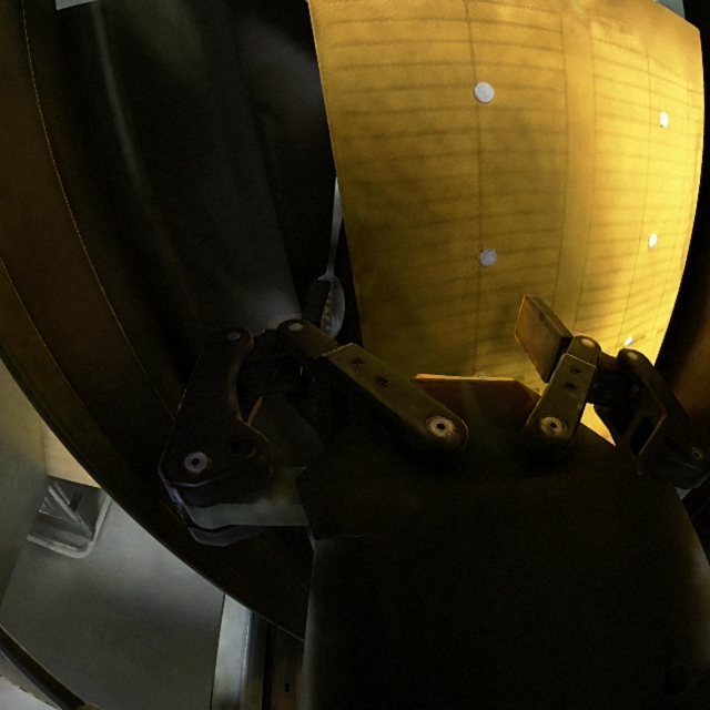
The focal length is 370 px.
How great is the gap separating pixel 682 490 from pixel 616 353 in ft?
0.577

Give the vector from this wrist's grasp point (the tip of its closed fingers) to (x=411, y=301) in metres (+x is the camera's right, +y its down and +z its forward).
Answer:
(-0.006, 0.003, 0.005)

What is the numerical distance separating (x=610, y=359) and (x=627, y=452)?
0.034m

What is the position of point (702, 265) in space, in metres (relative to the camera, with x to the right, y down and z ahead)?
(0.254, -0.065, 0.177)

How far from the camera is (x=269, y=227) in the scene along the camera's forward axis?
0.220 m

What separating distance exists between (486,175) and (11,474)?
687 millimetres

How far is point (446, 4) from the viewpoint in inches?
3.63

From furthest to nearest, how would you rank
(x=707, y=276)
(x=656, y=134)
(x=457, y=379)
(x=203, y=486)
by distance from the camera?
1. (x=707, y=276)
2. (x=656, y=134)
3. (x=457, y=379)
4. (x=203, y=486)

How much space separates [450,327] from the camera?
0.591 feet

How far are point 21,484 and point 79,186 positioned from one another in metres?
0.671

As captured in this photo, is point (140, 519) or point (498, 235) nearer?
point (140, 519)

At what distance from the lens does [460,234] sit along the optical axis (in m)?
0.152

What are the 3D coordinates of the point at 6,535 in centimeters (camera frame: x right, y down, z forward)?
(-60.3, 31.1, 37.2)

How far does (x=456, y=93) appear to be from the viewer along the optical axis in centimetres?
11.5

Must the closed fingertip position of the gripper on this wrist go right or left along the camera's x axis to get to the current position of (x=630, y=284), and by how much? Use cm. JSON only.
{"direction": "right", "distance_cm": 13.9}

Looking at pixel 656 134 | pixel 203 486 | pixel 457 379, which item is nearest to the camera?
pixel 203 486

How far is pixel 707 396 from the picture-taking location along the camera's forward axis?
0.187m

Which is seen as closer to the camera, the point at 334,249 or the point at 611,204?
the point at 611,204

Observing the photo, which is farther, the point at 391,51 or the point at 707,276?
the point at 707,276

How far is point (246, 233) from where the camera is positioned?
17.6 cm

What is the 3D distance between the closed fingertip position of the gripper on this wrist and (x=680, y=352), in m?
0.241

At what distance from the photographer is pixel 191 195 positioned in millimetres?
115

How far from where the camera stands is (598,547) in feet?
0.098

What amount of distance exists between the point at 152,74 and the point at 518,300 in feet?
0.615

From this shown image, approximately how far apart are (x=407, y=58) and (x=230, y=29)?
0.138 meters

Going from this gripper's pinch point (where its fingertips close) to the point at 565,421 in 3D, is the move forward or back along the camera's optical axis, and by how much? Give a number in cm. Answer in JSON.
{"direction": "back", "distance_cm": 9.2}

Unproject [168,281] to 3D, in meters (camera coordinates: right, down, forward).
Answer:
(-0.058, -0.023, 0.102)
